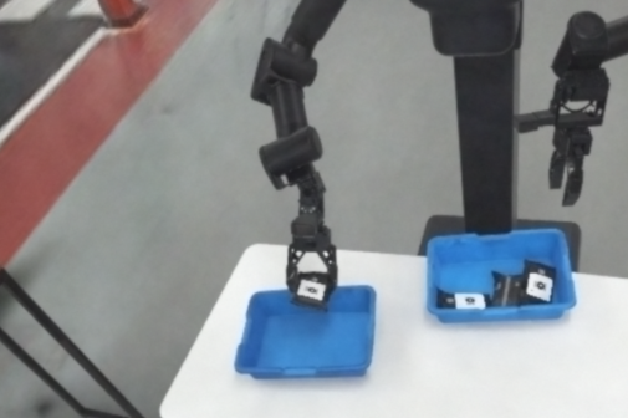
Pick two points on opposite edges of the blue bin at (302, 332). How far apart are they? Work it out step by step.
Physical span ≈ 31.7 cm
Edges: (242, 334), (374, 330)
Span in pixels = √((374 - 242)² + (334 - 330)²) = 132 px
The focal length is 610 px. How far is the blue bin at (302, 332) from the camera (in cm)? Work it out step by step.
Depth = focal length · physical span / span in pixels = 610 · 31.7 / 132 = 146.5 cm
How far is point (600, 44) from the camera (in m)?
1.175
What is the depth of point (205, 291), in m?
2.773
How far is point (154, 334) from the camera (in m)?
2.675
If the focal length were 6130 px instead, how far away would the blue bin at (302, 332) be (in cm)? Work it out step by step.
Depth = focal length · physical span / span in pixels = 6130 · 31.7 / 132 = 1472.1 cm
